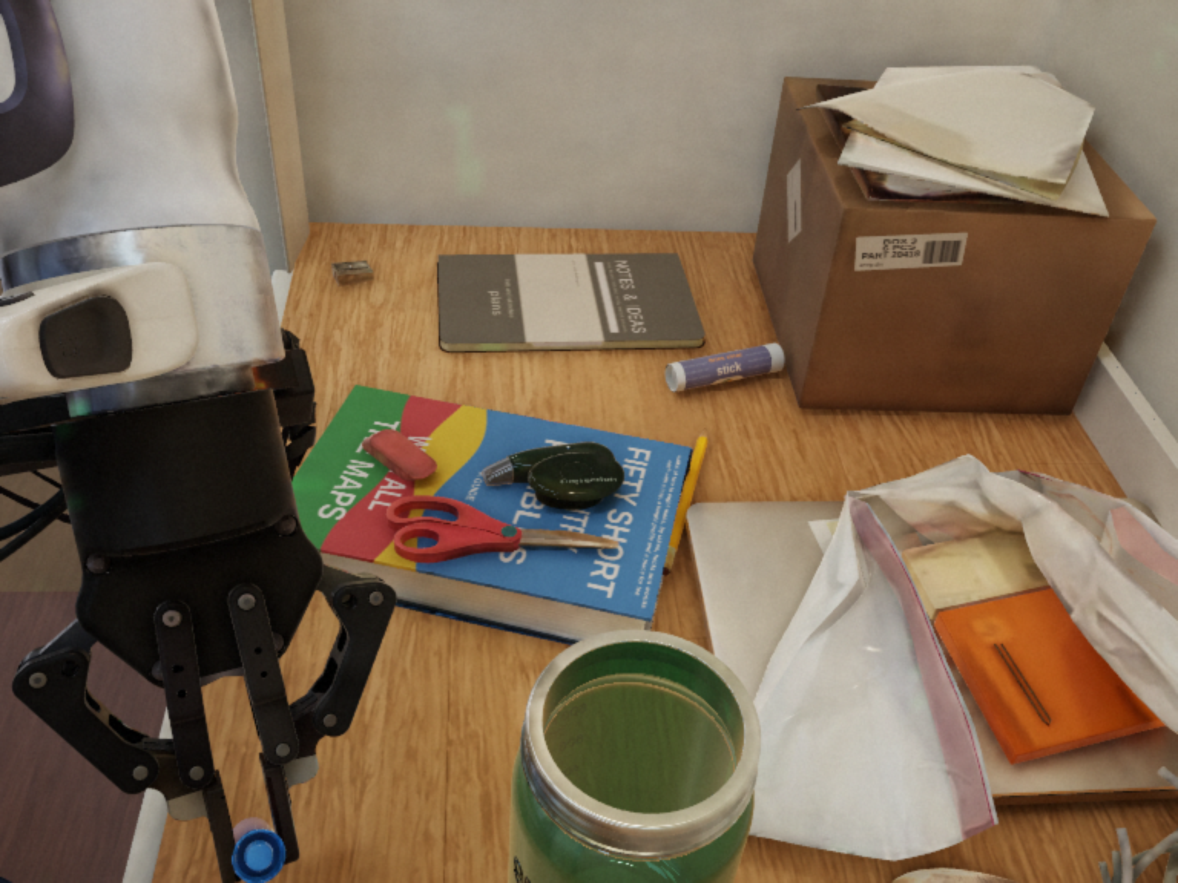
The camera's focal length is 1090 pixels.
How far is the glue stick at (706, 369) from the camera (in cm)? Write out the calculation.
Actual size ≈ 8.2 cm
Edge pixels: (666, 378), (771, 357)
Size in the image = √((771 - 666)² + (378 - 357)²) = 107 px
Distance from the camera = focal length · actual size / size in the image = 1090 · 8.2 / 107 = 83.5 cm
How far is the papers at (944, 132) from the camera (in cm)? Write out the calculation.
Actual size ≈ 17.3 cm
Edge pixels: (828, 124), (1083, 142)
Size in the image = √((1083 - 828)² + (142 - 124)²) = 256 px
Distance from the camera = focal length · actual size / size in the image = 1090 · 17.3 / 256 = 73.7 cm
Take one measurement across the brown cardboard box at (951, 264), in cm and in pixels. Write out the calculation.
Actual size ≈ 28.3 cm
Edge pixels: (758, 231), (1124, 294)
Size in the image = √((1124 - 758)² + (294 - 231)²) = 371 px
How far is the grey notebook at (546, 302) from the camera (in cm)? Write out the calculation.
Actual size ≈ 20.9 cm
Edge pixels: (437, 303), (694, 301)
Size in the image = √((694 - 437)² + (303 - 301)²) = 257 px
Distance from the camera = focal length · actual size / size in the image = 1090 · 20.9 / 257 = 88.6 cm
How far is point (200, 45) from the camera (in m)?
0.364
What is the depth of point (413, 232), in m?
0.967
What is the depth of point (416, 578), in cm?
63.5
